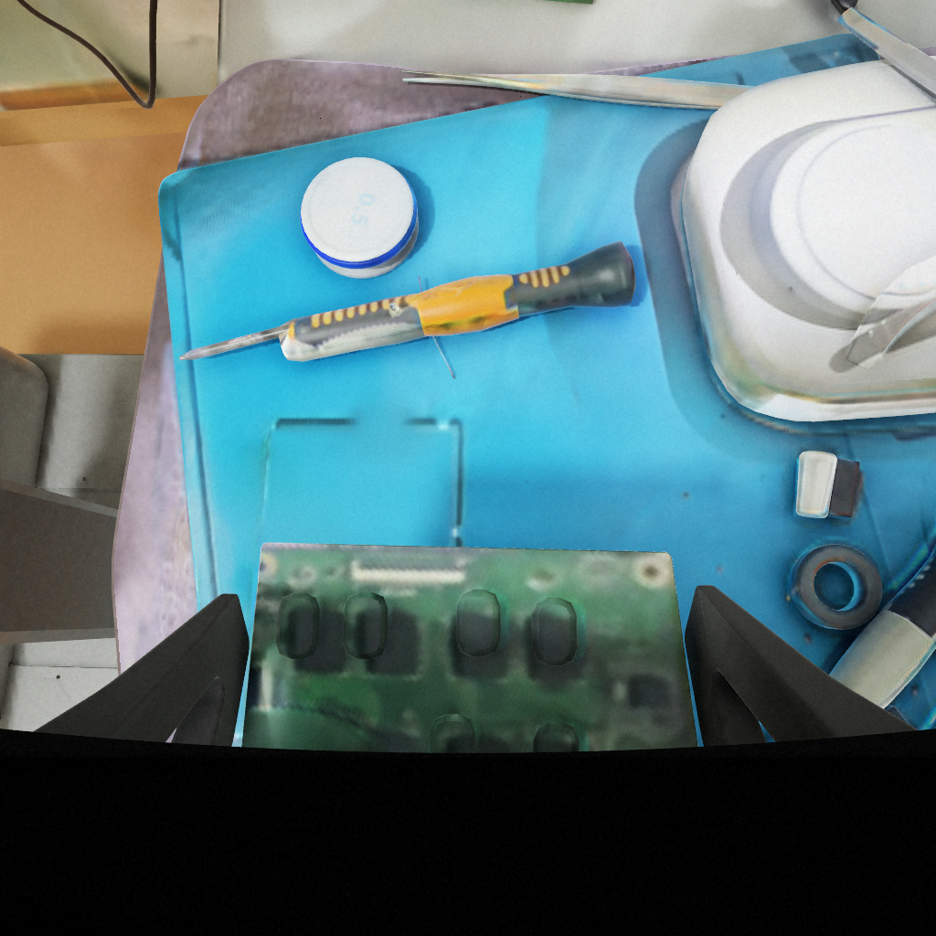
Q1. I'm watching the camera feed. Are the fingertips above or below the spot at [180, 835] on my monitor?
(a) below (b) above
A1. (b)

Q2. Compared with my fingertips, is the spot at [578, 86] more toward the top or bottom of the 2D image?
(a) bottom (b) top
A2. (b)

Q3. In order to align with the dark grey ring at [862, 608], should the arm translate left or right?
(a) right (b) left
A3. (a)

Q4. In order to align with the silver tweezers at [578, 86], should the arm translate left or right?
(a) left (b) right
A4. (b)

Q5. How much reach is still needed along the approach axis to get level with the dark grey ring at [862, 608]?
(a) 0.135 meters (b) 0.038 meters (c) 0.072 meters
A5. (b)

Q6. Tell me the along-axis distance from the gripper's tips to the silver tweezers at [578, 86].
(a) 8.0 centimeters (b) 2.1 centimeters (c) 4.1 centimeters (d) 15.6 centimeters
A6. (d)

